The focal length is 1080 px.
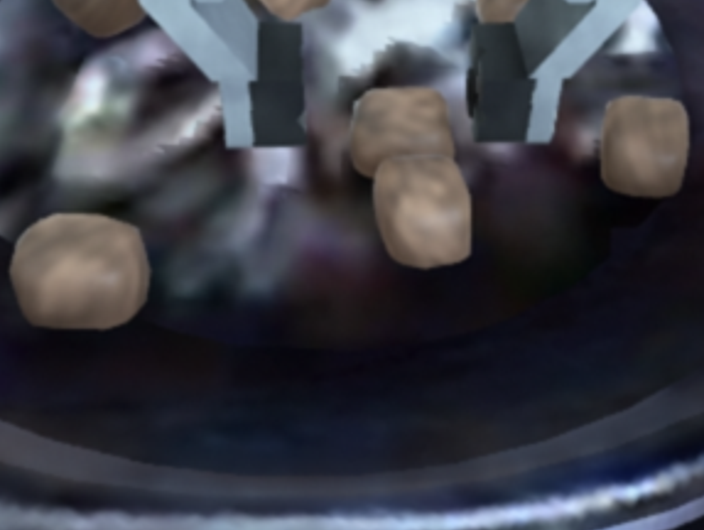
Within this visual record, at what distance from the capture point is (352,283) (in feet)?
0.658

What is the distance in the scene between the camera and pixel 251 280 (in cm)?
19.8

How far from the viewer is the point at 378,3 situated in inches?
10.15

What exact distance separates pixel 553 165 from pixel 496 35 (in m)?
0.037

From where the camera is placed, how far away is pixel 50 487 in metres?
0.126

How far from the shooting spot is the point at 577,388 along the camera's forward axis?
6.90 inches

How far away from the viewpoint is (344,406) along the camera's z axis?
0.182 metres

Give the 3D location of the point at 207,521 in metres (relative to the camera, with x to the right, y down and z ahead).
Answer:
(-0.015, 0.028, 0.121)

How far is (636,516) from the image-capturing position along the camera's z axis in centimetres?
11.9

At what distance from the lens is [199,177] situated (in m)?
0.221

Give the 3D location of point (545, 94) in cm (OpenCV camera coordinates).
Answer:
(3.5, -3.1, 19.2)

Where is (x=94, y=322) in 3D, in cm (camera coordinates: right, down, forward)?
(-4.3, 0.9, 18.9)

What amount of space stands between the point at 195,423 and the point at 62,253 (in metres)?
0.036

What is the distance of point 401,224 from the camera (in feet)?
0.629
